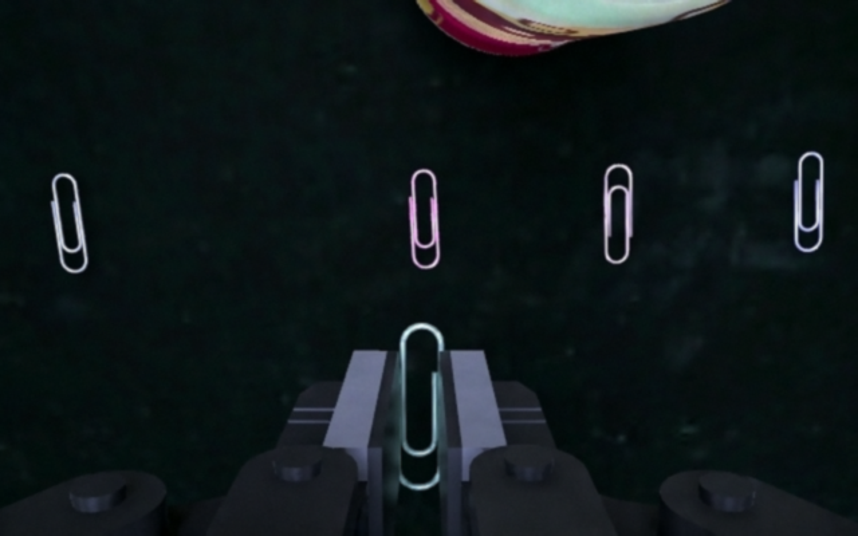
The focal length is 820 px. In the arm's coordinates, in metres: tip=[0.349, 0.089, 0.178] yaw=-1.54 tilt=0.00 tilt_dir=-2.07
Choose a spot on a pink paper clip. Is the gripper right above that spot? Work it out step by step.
Pink paper clip: pixel (414, 221)
Spot straight below the gripper: (422, 263)
Offset right in the image ≈ -0.002 m
Offset up in the image ≈ 0.013 m
Image right, in the arm's axes = (cos(yaw), sin(yaw)) = (cos(-1.54), sin(-1.54)) = (0.031, -1.000)
Image up, in the arm's axes = (-sin(yaw), cos(yaw)) = (1.000, 0.031)
Move = offset right × image right + offset up × image up = -0.002 × (0.031, -1.000) + 0.013 × (1.000, 0.031) = (0.013, 0.002) m
Goal = tip + move = (0.349, 0.089) + (0.013, 0.002) = (0.362, 0.091) m
Distance to move = √(0.013² + 0.002²) = 0.013 m
Lined up (within 0.02 m)? 0.013 < 0.02, so yes
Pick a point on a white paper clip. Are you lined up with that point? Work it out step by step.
White paper clip: pixel (55, 205)
Spot straight below the gripper: (422, 263)
Offset right in the image ≈ -0.101 m
Offset up in the image ≈ 0.017 m
Image right, in the arm's axes = (cos(yaw), sin(yaw)) = (cos(-1.54), sin(-1.54)) = (0.031, -1.000)
Image up, in the arm's axes = (-sin(yaw), cos(yaw)) = (1.000, 0.031)
Move = offset right × image right + offset up × image up = -0.101 × (0.031, -1.000) + 0.017 × (1.000, 0.031) = (0.014, 0.102) m
Goal = tip + move = (0.349, 0.089) + (0.014, 0.102) = (0.363, 0.191) m
Distance to move = √(0.014² + 0.102²) = 0.103 m
Lined up (within 0.02 m)? 0.103 ≥ 0.02, so no
